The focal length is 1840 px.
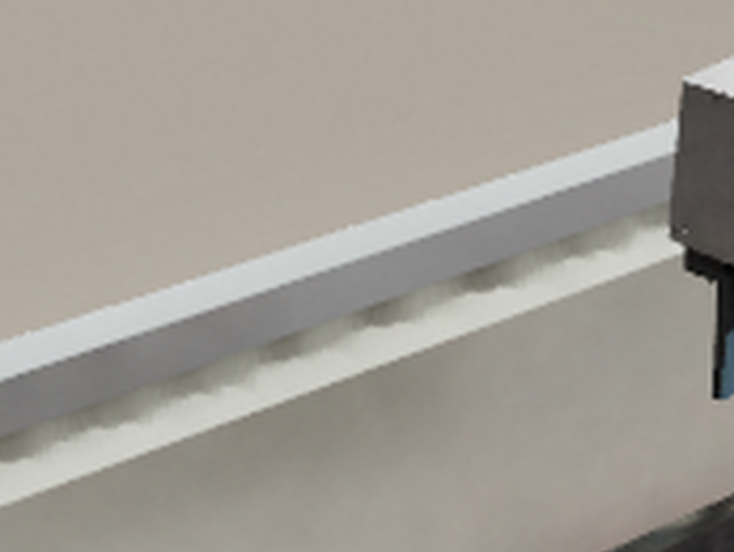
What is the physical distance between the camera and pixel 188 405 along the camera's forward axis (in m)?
0.917

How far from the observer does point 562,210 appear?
1.024 meters

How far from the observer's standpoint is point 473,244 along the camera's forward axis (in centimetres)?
100.4

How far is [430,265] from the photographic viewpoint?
99.5 centimetres

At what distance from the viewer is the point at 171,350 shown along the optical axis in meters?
0.939

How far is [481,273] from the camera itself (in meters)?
1.006

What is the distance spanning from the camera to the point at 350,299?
0.978 m
